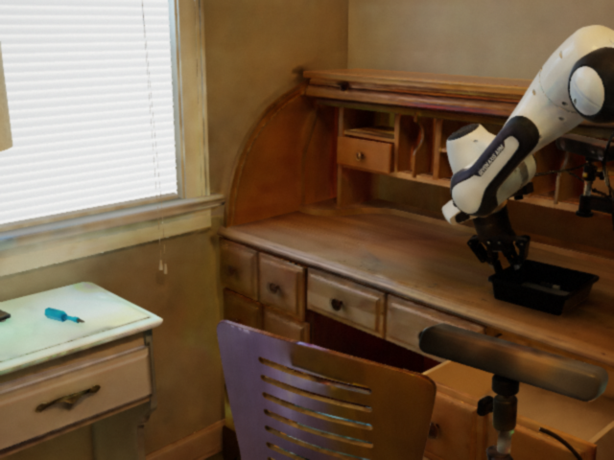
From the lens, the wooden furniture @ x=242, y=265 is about 205 cm away.
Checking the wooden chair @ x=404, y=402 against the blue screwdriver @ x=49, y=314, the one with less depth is the wooden chair.
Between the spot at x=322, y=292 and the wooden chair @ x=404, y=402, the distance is 67 cm.
